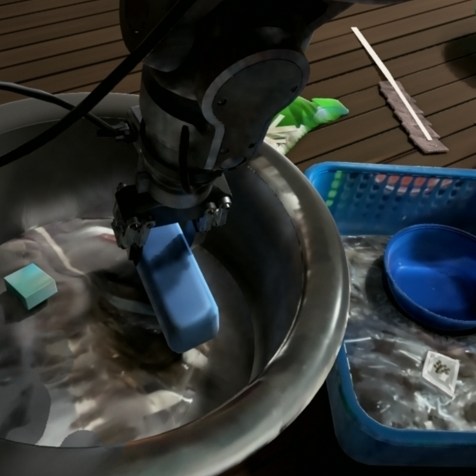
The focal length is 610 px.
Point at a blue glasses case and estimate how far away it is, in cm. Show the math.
Pixel: (166, 246)
Opposite edges: (149, 298), (202, 276)
Apparent span = √((202 − 149)² + (298 − 276)²) = 57 px
Real span ≈ 5.4 cm
Depth = focal length × real span ÷ apparent span = 610 × 5.4 ÷ 57 = 57.8 cm
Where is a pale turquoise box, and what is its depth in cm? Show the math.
Pixel: (39, 284)
Opposite edges: (13, 295), (47, 274)
Apparent span = √((47 − 13)² + (295 − 274)²) = 40 px
Real span ≈ 3.8 cm
Depth = focal length × real span ÷ apparent span = 610 × 3.8 ÷ 40 = 58.0 cm
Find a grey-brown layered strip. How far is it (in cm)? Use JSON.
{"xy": [403, 105], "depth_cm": 115.6}
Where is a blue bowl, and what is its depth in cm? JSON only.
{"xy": [429, 263], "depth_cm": 88.1}
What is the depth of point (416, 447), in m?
0.62
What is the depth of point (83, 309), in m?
0.58
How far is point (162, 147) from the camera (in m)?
0.40
